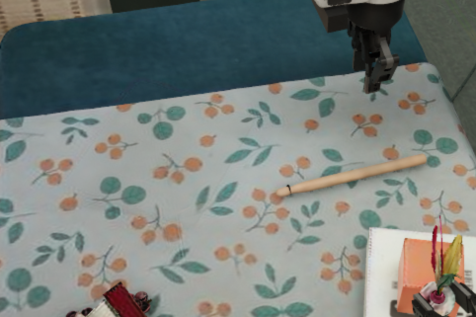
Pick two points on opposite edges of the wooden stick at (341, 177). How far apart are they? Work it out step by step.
Physical size ~ 23.5 cm
Endpoints: (276, 193), (426, 158)
Apparent size = sqrt((426 - 276)**2 + (193 - 158)**2) = 154 px
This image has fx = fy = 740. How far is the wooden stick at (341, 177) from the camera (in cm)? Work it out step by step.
Depth = focal length * physical size / apparent size = 740 * 23.5 / 154 = 112.9 cm
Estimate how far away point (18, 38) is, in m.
1.29
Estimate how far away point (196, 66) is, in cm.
126.0
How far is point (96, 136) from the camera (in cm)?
115.4
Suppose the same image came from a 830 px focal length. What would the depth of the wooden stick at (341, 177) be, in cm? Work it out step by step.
Depth = focal length * physical size / apparent size = 830 * 23.5 / 154 = 126.7 cm
